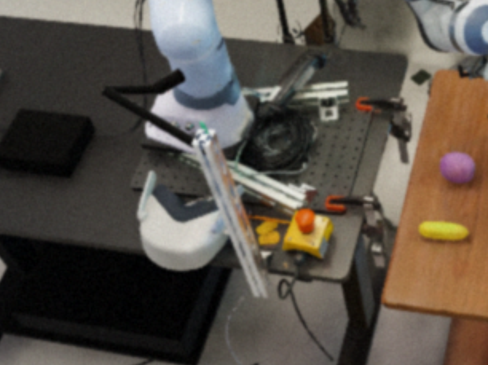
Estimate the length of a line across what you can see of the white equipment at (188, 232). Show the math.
Real size ≈ 17.1 cm
Opposite edges: (138, 210), (221, 247)
Size in the image = √((221 − 138)² + (247 − 210)²) = 91 px
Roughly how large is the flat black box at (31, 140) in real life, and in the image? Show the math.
Real size ≈ 17.5 cm
Opposite edges: (2, 137), (86, 148)
Size in the image = √((86 − 2)² + (148 − 137)²) = 85 px
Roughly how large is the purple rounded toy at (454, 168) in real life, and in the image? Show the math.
Real size ≈ 6.7 cm
Opposite edges: (440, 168), (474, 168)
Size in the image = 474 − 440 = 34 px
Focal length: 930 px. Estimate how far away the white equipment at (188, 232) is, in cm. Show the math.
Distance = focal length × real size / size in the image = 930 × 17.1 / 91 = 174.8 cm
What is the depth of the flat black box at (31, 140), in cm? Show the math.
Distance = focal length × real size / size in the image = 930 × 17.5 / 85 = 191.5 cm
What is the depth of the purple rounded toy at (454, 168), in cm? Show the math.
Distance = focal length × real size / size in the image = 930 × 6.7 / 34 = 183.3 cm
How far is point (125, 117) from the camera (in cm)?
205.6
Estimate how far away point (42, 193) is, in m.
1.94
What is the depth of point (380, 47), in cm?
320.0
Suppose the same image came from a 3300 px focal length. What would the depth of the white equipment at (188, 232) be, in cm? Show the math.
Distance = focal length × real size / size in the image = 3300 × 17.1 / 91 = 620.1 cm
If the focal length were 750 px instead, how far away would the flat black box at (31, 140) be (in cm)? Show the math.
Distance = focal length × real size / size in the image = 750 × 17.5 / 85 = 154.4 cm
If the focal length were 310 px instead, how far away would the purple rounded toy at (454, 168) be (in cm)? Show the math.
Distance = focal length × real size / size in the image = 310 × 6.7 / 34 = 61.1 cm
